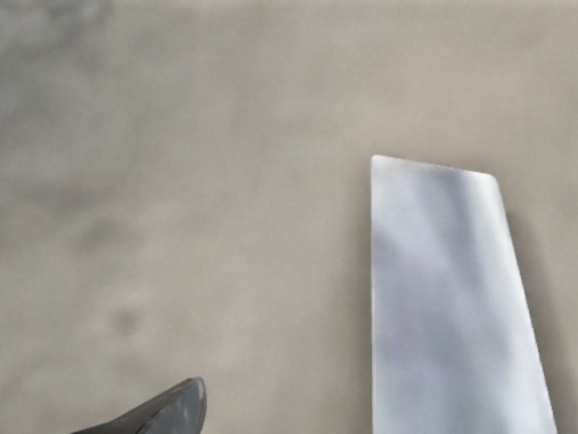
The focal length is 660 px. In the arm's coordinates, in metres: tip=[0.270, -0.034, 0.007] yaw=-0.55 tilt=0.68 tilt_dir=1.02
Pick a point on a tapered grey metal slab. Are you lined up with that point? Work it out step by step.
Tapered grey metal slab: pixel (440, 232)
Spot straight below the gripper: (399, 430)
Gap right in the image ≈ 0.021 m
Gap up in the image ≈ 0.066 m
Image right, in the arm's axes = (cos(yaw), sin(yaw)) = (cos(-0.55), sin(-0.55)) = (0.853, -0.523)
Image up, in the arm's axes = (-sin(yaw), cos(yaw)) = (0.523, 0.853)
Move = gap right × image right + gap up × image up = 0.021 × (0.853, -0.523) + 0.066 × (0.523, 0.853) = (0.052, 0.045) m
Target = tip + move = (0.270, -0.034) + (0.052, 0.045) = (0.322, 0.011) m
Length of the move = √(0.052² + 0.045²) = 0.069 m
Lined up (within 0.02 m)? 0.069 ≥ 0.02, so no
